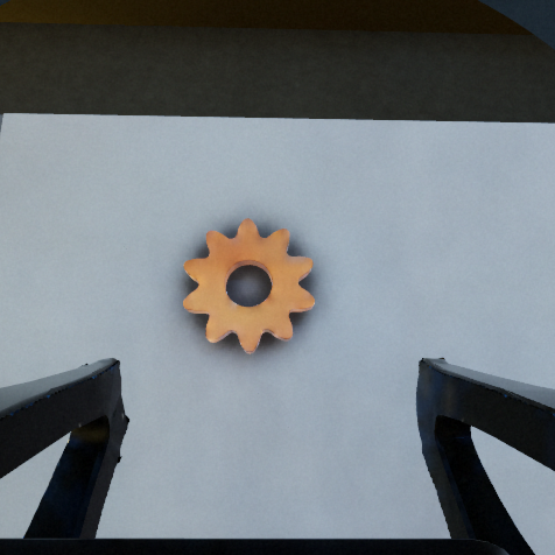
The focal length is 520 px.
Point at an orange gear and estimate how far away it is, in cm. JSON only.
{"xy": [276, 303], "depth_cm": 21.0}
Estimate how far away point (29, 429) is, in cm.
6.9
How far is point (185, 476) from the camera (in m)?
0.21
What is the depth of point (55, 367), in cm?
21.7
